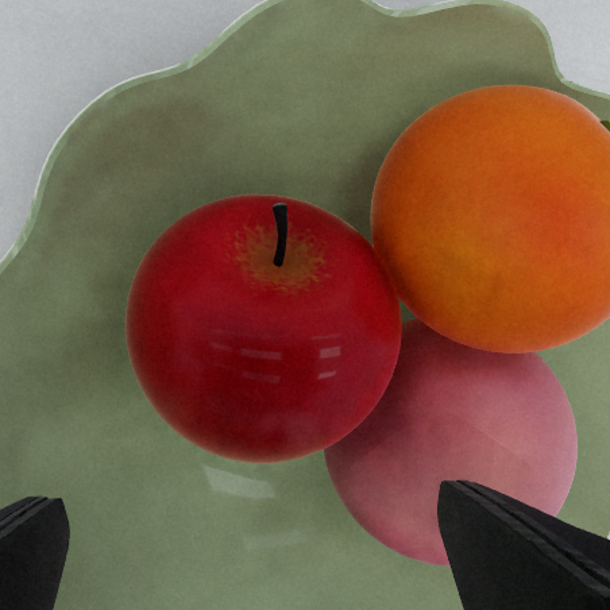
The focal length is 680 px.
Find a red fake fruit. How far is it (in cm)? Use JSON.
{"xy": [319, 328], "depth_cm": 16.4}
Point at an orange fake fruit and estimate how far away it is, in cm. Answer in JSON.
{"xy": [494, 217], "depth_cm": 16.0}
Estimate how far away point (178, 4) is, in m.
0.215
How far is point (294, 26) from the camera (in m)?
0.171
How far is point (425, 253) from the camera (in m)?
0.171
